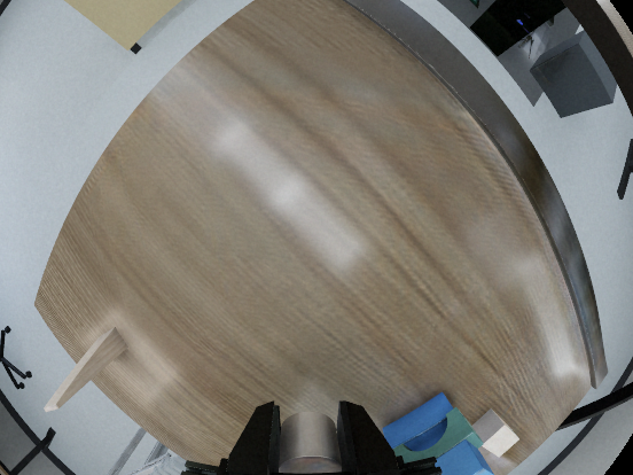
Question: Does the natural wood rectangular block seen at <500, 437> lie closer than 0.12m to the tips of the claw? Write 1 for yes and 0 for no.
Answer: 0

